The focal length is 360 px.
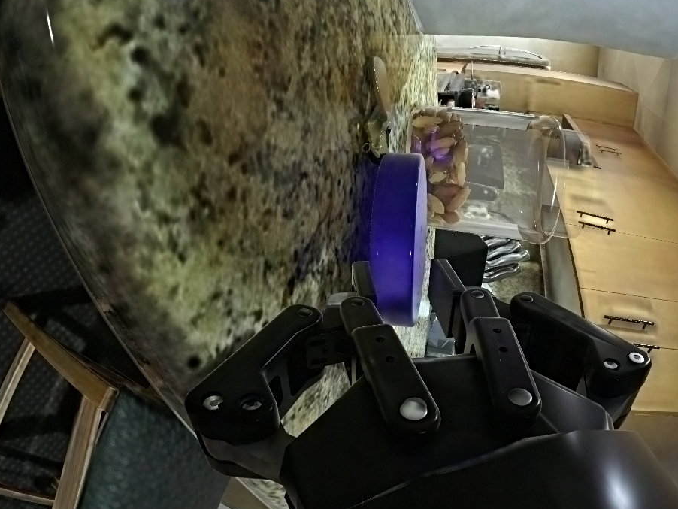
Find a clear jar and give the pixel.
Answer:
(500, 159)

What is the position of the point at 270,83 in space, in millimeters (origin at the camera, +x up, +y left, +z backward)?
(57, 23, -109)

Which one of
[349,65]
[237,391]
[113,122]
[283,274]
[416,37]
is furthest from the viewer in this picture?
[416,37]

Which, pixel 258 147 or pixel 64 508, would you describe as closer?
pixel 258 147

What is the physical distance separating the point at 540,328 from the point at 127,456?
59.3 centimetres

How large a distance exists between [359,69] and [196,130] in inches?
5.05

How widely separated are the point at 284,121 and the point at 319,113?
0.029m

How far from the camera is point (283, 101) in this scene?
0.118 m

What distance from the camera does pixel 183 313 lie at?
0.294 ft

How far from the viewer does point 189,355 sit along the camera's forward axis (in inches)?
3.75

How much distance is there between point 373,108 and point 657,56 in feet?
1.059

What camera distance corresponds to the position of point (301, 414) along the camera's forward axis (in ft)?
0.578

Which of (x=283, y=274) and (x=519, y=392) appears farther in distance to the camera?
(x=283, y=274)

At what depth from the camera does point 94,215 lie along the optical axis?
0.064m

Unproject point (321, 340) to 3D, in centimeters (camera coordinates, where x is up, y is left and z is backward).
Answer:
(-2.9, 0.6, -11.8)

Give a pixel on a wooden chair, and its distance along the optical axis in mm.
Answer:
(154, 446), 482 mm

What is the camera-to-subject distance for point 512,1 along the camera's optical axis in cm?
22.3

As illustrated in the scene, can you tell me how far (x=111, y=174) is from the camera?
63mm

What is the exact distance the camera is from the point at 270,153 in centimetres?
11.6
